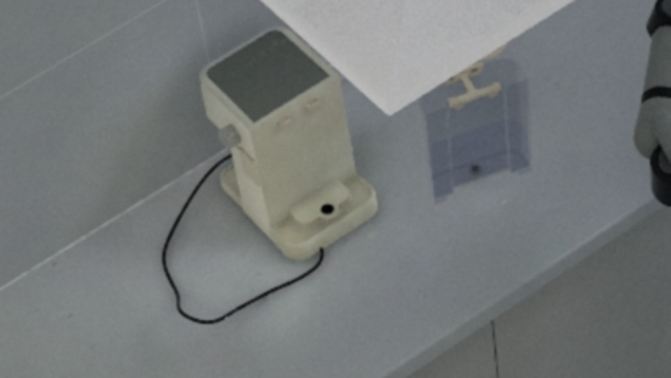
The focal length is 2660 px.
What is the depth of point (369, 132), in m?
4.661
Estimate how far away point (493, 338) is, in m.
4.568
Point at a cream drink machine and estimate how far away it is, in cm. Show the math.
Pixel: (296, 193)
Opposite edges: (251, 36), (317, 251)
Size in pixels = √((317 - 251)² + (251 - 36)²) = 225 px
True size ≈ 37.8 cm
Depth = focal length · true size / size in pixels = 2660 · 37.8 / 225 = 446.9 cm
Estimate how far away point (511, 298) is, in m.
4.402
